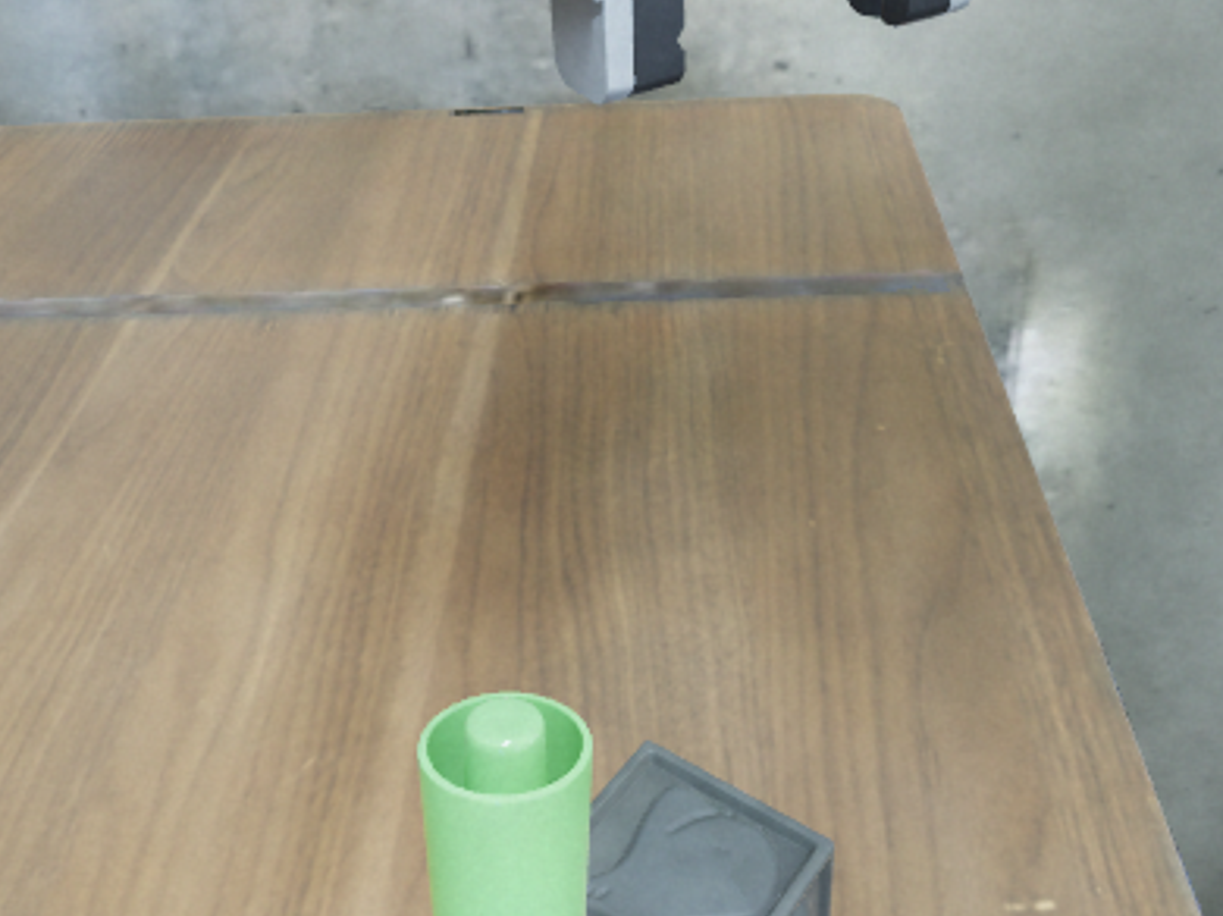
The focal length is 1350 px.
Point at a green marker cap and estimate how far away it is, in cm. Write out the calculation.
Position in the image: (512, 763)
Edges: (426, 845), (588, 845)
Span in pixels = 588 - 426 = 162 px
Physical span ≈ 1.6 cm
Depth = focal length · physical span / span in pixels = 1350 · 1.6 / 162 = 13.3 cm
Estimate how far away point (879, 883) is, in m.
0.362
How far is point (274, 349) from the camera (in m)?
0.611
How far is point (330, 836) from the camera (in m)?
0.386
